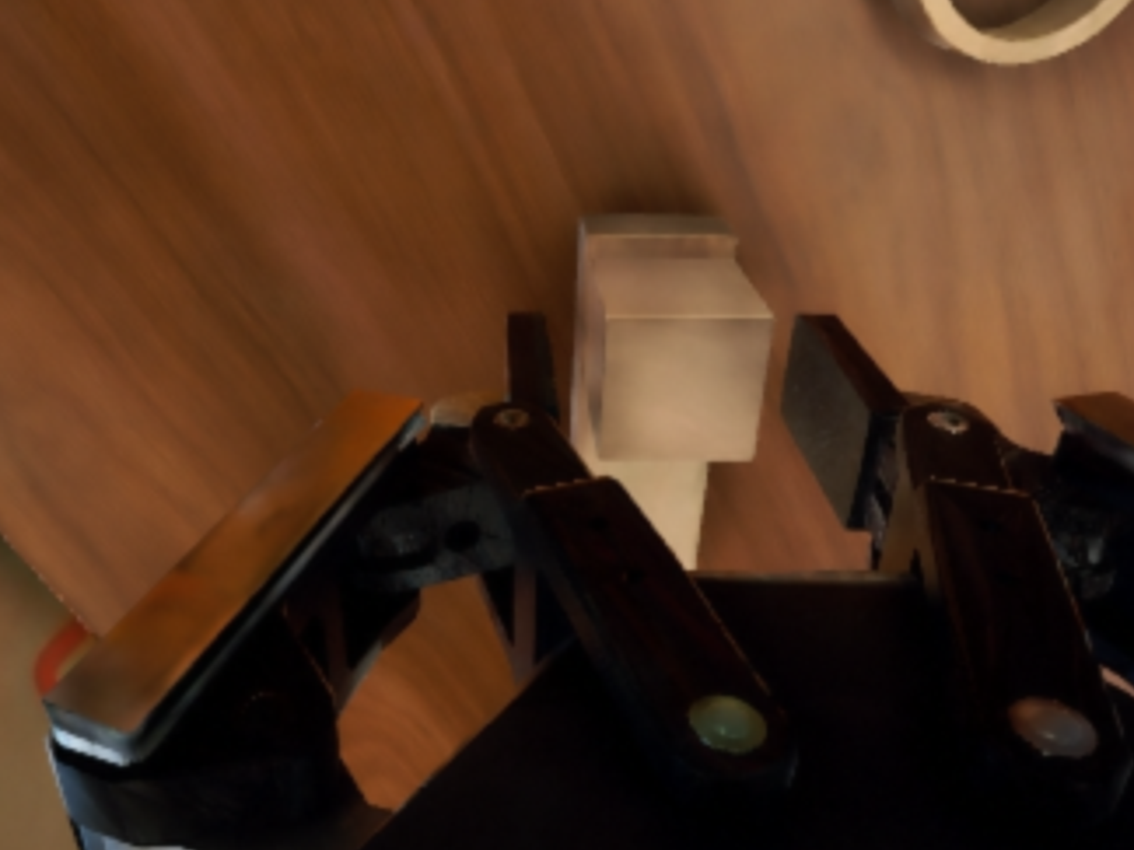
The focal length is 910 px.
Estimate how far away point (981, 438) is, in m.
0.12
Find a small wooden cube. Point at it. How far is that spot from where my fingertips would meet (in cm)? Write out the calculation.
Where the fingertips would meet: at (662, 355), depth ≈ 17.0 cm
Small wooden cube: at (705, 397), depth ≈ 15.7 cm
Forward = object depth − fingertip depth = 15.7 − 17.0 = -1.3 cm
Right of the fingertips ≈ 0.5 cm
Down from the fingertips ≈ 0.7 cm
Distance = √(forward² + right² + down²) = √((-1.3)² + 0.5² + 0.7²) = 1.6 cm
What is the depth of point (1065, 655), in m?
0.08
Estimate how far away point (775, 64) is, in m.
0.17
